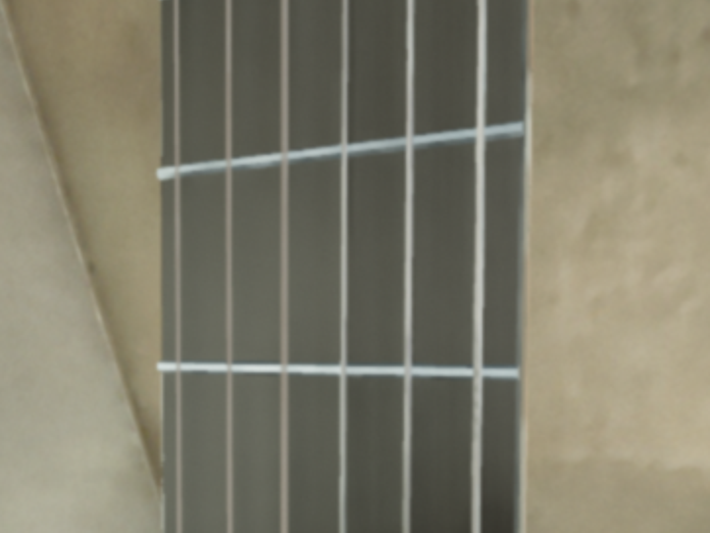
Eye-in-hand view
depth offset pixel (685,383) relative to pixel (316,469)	36.9 cm.
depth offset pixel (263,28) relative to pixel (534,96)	-33.1 cm.
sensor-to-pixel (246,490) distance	9.8 cm.
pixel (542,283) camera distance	46.7 cm.
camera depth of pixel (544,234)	45.8 cm.
